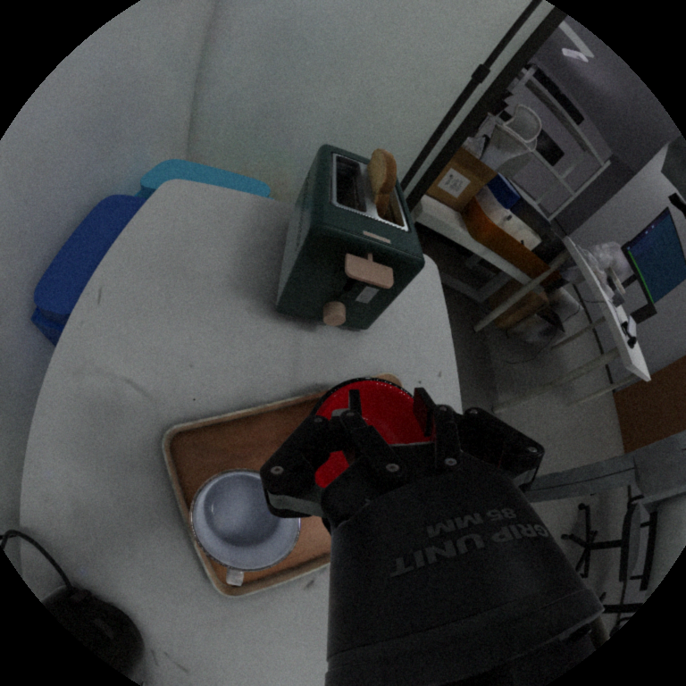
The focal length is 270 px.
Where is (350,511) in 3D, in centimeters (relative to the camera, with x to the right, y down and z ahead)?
(0.3, 6.2, 8.7)

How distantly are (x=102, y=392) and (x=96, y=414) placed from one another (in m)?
0.026

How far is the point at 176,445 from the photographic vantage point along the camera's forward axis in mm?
236

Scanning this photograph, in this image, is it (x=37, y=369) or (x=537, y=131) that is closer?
(x=37, y=369)

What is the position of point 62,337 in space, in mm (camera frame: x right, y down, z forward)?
(-357, -7, 217)

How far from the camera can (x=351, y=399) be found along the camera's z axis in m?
0.181

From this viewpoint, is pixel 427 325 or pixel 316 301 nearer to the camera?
pixel 316 301

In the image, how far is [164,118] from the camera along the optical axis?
1.412 ft

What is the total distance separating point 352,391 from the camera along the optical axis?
0.636 feet

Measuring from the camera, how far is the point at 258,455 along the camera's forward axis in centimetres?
26.7

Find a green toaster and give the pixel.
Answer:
(331,255)

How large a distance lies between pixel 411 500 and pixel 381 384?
0.232 m

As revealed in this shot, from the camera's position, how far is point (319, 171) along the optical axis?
285mm

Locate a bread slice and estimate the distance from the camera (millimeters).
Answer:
(385, 175), 259 millimeters

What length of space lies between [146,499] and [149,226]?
0.390 meters

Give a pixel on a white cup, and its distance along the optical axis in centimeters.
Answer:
(225, 500), 23.0 centimeters

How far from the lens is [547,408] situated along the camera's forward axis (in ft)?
4.738

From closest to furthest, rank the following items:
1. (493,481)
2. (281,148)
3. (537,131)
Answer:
(493,481) → (281,148) → (537,131)

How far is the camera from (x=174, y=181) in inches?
15.59

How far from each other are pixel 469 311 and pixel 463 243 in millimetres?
619
